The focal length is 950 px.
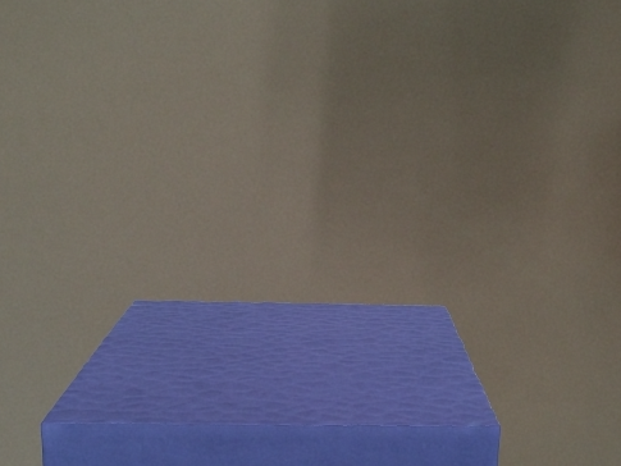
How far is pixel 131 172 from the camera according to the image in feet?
1.05

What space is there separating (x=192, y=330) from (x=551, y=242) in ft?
0.62

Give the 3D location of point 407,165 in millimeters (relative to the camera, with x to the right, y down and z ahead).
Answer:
(33, -22, 318)

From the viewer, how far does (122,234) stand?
1.059ft

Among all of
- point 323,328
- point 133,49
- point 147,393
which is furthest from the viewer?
point 133,49

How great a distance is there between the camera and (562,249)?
0.32 meters

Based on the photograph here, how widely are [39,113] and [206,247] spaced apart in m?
0.07

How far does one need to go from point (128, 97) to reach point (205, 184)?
3.8 cm

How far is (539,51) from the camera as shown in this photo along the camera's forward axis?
12.27 inches

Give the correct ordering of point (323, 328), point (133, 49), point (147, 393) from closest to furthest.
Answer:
point (147, 393), point (323, 328), point (133, 49)

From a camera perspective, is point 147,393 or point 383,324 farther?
point 383,324

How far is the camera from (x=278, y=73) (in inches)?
12.35

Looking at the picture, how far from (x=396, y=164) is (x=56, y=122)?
0.11m

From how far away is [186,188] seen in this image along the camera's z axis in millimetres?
320

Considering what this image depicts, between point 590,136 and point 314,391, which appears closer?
point 314,391

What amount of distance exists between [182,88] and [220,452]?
0.21 m

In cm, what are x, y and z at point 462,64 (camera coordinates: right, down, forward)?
(5.0, -5.5, 31.3)

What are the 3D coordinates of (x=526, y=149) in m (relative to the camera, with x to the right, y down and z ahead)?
(0.072, -0.028, 0.317)

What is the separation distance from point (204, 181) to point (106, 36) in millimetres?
57

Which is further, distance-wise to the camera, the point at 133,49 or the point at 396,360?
the point at 133,49

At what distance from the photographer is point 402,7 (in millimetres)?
310

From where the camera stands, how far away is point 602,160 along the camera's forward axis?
0.32 m

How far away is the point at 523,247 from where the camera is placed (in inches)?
12.67
